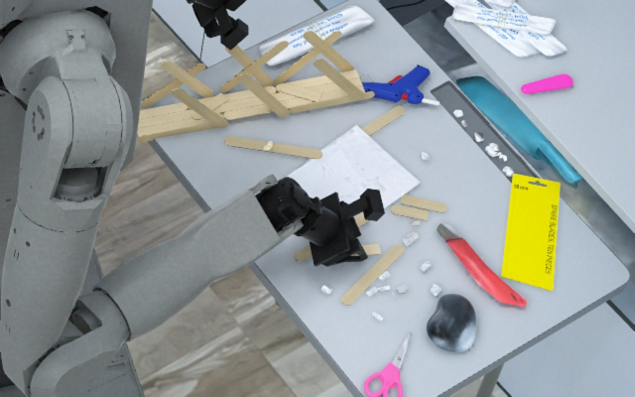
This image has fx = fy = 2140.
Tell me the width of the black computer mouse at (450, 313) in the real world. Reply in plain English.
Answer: Close to 0.07 m.
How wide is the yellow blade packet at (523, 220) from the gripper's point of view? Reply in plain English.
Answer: Roughly 0.08 m.
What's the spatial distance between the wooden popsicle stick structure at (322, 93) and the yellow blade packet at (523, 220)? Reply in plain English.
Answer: Just about 0.39 m.
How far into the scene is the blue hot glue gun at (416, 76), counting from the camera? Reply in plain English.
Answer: The depth is 3.60 m.
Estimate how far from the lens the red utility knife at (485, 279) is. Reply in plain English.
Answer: Close to 3.39 m.
